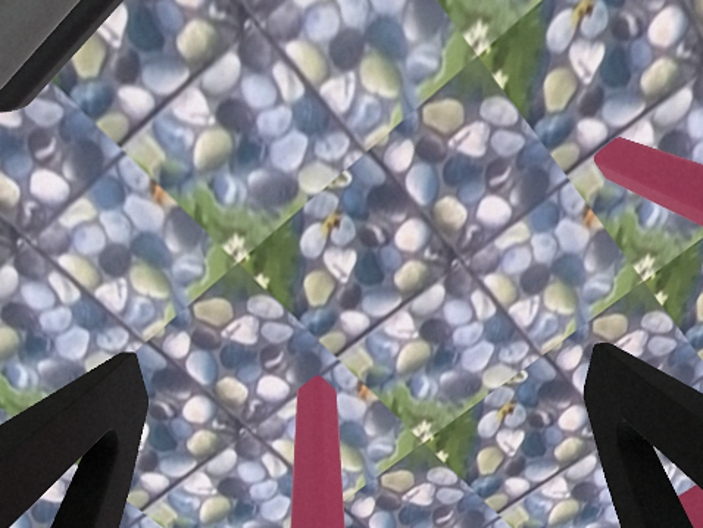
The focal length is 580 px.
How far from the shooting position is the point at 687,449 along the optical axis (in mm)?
82

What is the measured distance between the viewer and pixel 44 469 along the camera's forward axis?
3.26 inches

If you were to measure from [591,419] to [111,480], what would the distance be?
9.0 cm

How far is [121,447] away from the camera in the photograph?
0.349 feet

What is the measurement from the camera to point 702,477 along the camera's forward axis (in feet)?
0.261

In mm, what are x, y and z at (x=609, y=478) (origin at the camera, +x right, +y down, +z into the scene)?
(47, 39, 107)

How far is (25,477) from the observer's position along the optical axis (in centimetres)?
7.9

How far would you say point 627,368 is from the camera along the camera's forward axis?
9.9 centimetres

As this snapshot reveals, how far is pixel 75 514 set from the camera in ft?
0.324

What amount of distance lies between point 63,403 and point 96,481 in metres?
0.020

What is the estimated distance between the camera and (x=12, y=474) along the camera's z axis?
7.6 centimetres

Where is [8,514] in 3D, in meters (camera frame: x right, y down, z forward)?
(-0.044, 0.032, 0.075)

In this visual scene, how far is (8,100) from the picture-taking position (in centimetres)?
56.1

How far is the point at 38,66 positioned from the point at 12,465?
22.96 inches

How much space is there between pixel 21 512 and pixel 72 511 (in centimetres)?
2.3

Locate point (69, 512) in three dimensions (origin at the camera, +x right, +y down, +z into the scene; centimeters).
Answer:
(-4.7, 4.2, 9.9)
